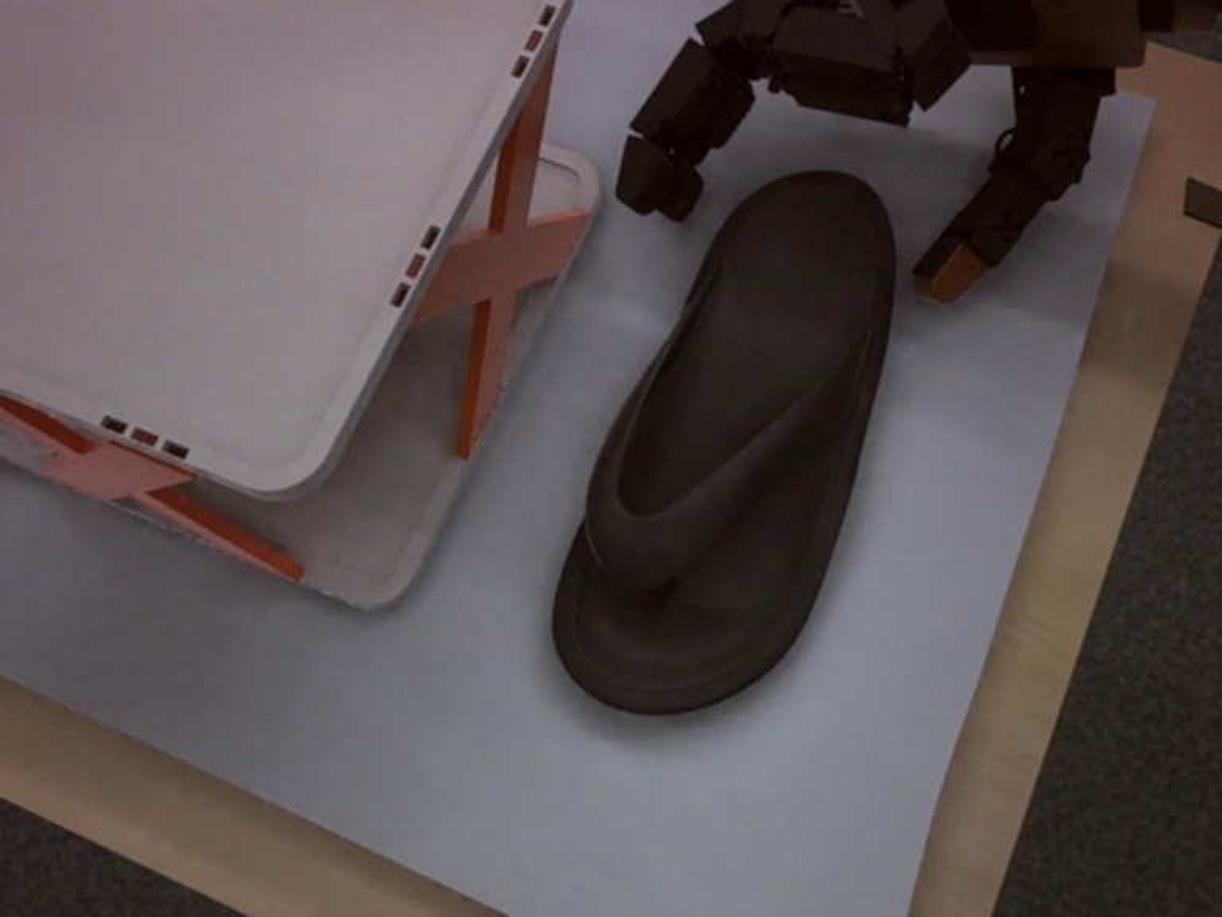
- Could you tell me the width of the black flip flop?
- 11.4 cm
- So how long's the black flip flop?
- 28.2 cm
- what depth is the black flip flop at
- 61.7 cm
